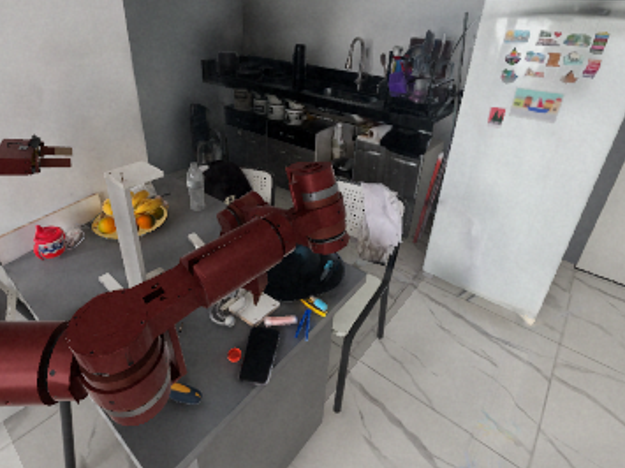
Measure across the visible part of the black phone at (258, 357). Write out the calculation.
Physical span ≈ 16.1 cm
Opposite edges: (252, 385), (266, 327)
Span in pixels = √((266 − 252)² + (385 − 327)²) = 60 px
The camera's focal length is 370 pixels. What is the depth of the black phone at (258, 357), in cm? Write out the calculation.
Depth = focal length × physical span ÷ span in pixels = 370 × 16.1 ÷ 60 = 99.3 cm
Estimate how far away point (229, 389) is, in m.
0.867
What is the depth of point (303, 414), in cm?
134.6
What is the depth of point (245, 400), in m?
0.856
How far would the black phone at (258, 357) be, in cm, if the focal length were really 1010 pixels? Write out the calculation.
Depth = focal length × physical span ÷ span in pixels = 1010 × 16.1 ÷ 60 = 271.0 cm
